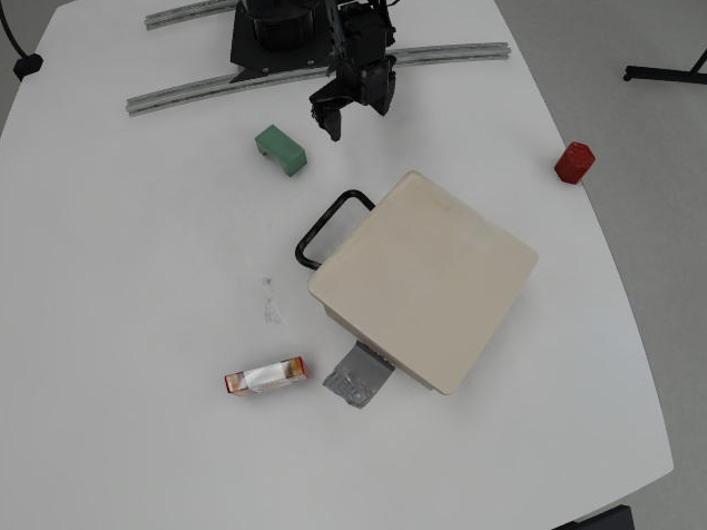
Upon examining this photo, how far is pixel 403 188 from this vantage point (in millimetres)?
398

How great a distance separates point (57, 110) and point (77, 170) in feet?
0.509

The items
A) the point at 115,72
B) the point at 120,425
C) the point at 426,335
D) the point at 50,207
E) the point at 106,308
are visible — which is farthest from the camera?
the point at 115,72

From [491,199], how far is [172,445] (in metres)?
0.459

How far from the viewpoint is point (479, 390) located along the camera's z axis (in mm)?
431

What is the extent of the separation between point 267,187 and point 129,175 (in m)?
0.199

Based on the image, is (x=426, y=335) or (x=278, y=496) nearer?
(x=426, y=335)

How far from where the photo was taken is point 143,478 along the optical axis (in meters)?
0.401

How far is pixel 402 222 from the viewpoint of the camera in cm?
38.6

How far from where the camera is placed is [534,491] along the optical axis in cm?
38.8

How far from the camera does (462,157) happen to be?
0.534 meters

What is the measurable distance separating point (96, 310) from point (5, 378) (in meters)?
0.172

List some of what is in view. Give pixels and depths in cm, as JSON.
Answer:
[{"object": "black drawer handle", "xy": [331, 212], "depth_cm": 46.0}, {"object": "red hexagonal block", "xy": [577, 167], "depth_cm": 48.4}, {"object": "green block", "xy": [282, 153], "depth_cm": 50.4}, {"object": "wooden drawer box", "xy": [459, 267], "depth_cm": 36.9}]

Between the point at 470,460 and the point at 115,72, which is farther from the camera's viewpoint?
the point at 115,72

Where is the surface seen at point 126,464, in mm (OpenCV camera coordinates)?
(-250, 215, 406)

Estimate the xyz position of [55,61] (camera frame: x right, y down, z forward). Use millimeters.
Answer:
(-568, -355, 634)

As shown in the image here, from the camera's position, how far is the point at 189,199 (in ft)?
1.701

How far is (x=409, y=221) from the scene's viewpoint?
1.267 ft
